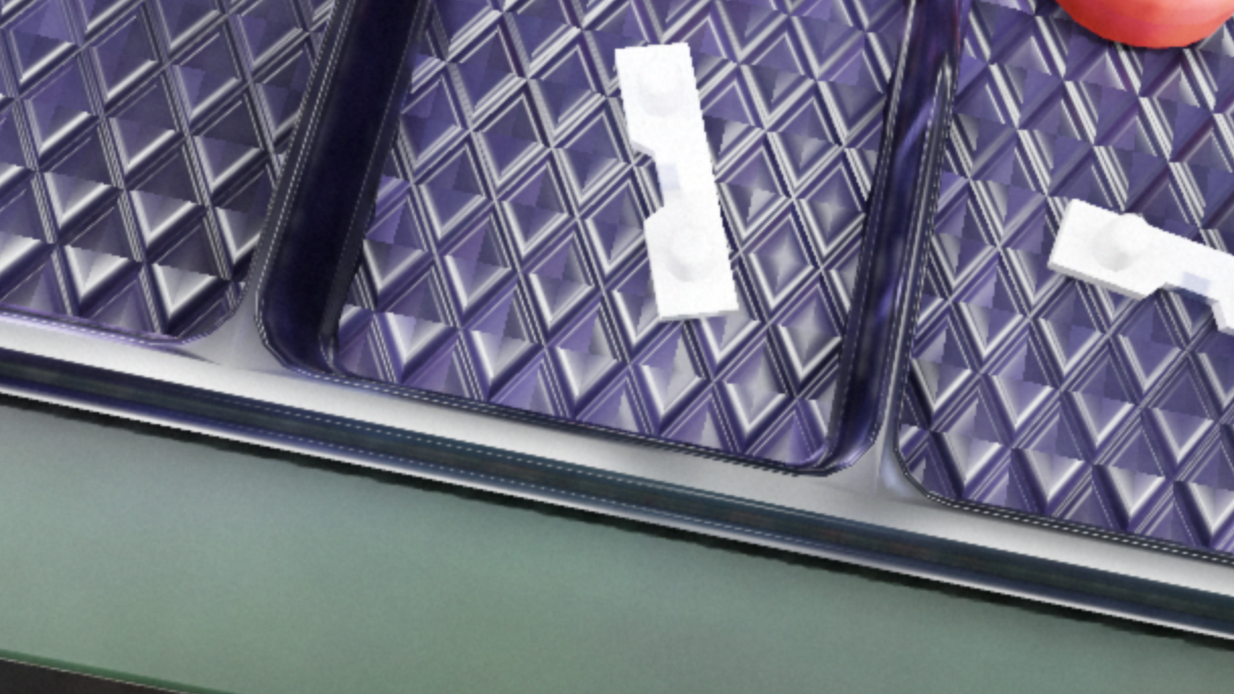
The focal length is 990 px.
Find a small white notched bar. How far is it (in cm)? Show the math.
Location: (646, 88)
Edge pixels: (651, 46), (699, 318)
Size in the image = sqrt((699 - 651)**2 + (318 - 46)**2) = 276 px
True size ~ 4.1 cm
Depth = focal length * true size / size in the image = 990 * 4.1 / 276 = 14.7 cm
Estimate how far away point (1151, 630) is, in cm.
13.6
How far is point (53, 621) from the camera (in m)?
0.12
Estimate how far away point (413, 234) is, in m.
0.14
